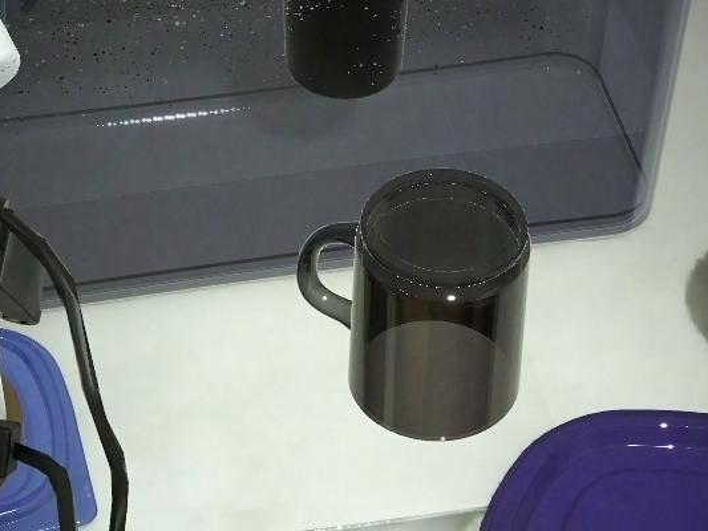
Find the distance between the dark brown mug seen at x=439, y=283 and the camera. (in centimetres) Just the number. 96.4
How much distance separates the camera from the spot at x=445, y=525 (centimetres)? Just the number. 100.2
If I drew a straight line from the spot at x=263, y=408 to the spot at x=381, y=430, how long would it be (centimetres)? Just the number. 5.0
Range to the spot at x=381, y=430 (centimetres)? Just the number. 102.9
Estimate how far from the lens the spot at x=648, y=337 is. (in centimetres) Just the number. 107.1
